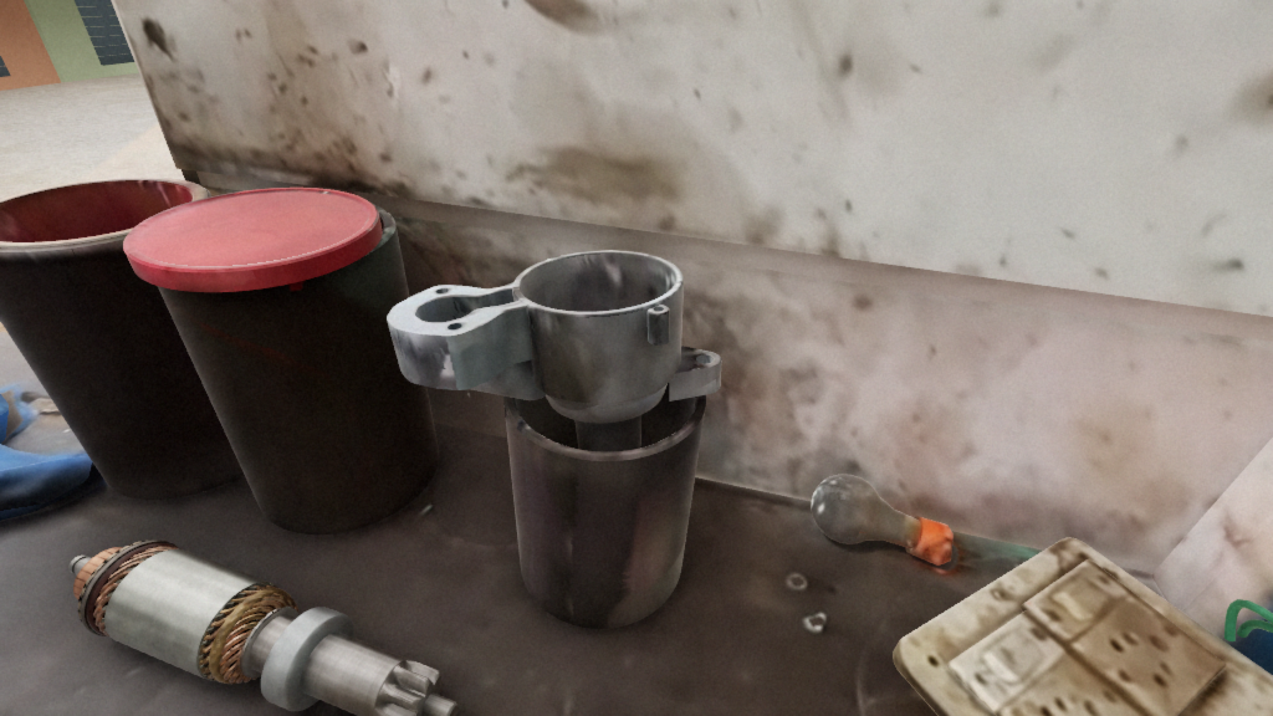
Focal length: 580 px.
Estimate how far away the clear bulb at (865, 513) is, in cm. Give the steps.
Actual span ≈ 8.2 cm
Opposite edges: (812, 501), (953, 533)
Apparent span = √((953 − 812)² + (533 − 501)²) = 145 px
Depth = focal length × actual span ÷ apparent span = 580 × 8.2 ÷ 145 = 32.8 cm
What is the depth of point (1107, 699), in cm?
23.5
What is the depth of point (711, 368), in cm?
26.7
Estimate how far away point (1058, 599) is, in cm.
27.2
